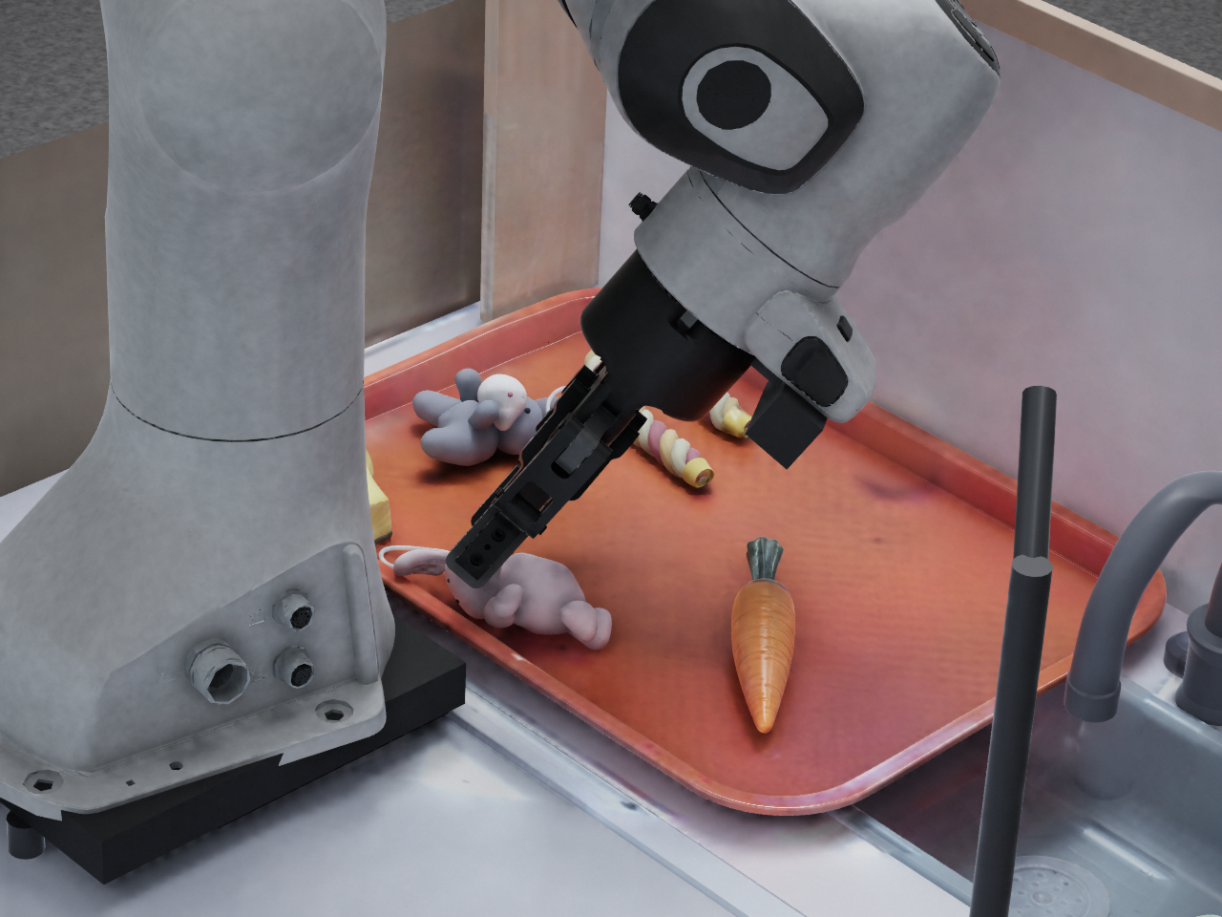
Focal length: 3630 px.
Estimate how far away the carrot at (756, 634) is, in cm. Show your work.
Physical span ≈ 3.0 cm
Endpoints: (731, 634), (795, 634)
Apparent span = 795 - 731 = 64 px
Distance from the camera = focal length * physical span / apparent span = 3630 * 3.0 / 64 = 170.2 cm
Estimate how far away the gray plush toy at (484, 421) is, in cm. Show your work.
Physical span ≈ 4.5 cm
Endpoints: (477, 464), (492, 375)
Apparent span = sqrt((492 - 477)^2 + (464 - 375)^2) = 90 px
Distance from the camera = focal length * physical span / apparent span = 3630 * 4.5 / 90 = 181.5 cm
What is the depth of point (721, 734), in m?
1.653
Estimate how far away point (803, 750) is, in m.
1.645
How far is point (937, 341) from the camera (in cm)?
182.8
